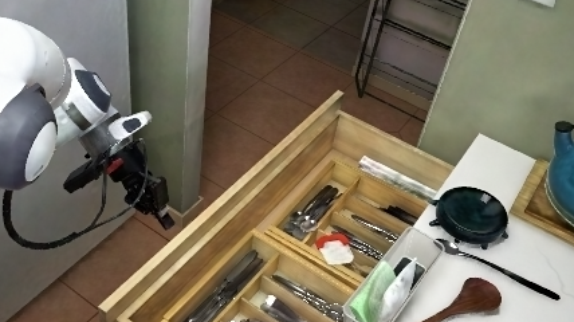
Operator: From the dark round dish seen at (x=484, y=220), how far is the clear plastic bin seen at (x=433, y=250)? Tell me briefly.
Robot: Roughly 0.16 m.
Operator: Distance of the clear plastic bin seen at (x=433, y=250) from the lens? Answer in a sentence.
Robot: Its depth is about 1.09 m.
Operator: Quick one: depth of the dark round dish seen at (x=484, y=220)? Tell me briefly.
Robot: 1.19 m, roughly.
Operator: The spot at (x=250, y=199) — depth? Tell me briefly.
Robot: Estimated at 1.31 m.
Operator: How far does the camera sit from the spot at (x=28, y=152)? Answer in a sentence.
Robot: That's 0.63 m.
